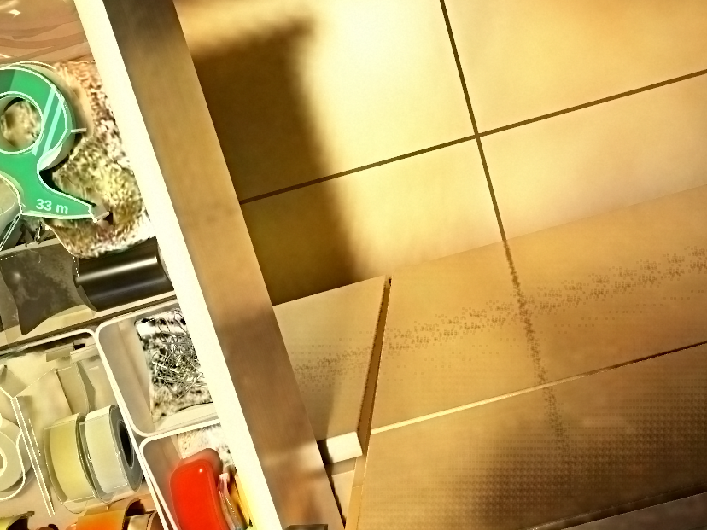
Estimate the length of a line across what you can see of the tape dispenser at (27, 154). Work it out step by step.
Actual size ≈ 7.9 cm
Endpoints: (5, 64), (43, 216)
Size in pixels = √((43 − 5)² + (216 − 64)²) = 157 px
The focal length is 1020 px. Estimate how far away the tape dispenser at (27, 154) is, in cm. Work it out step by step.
Distance from the camera = focal length × actual size ÷ size in pixels = 1020 × 7.9 ÷ 157 = 51.3 cm
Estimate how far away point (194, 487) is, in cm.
60.9
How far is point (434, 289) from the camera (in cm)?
107.6
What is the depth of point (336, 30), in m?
1.29
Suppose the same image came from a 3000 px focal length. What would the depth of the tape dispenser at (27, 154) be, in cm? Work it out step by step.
Distance from the camera = focal length × actual size ÷ size in pixels = 3000 × 7.9 ÷ 157 = 151.0 cm
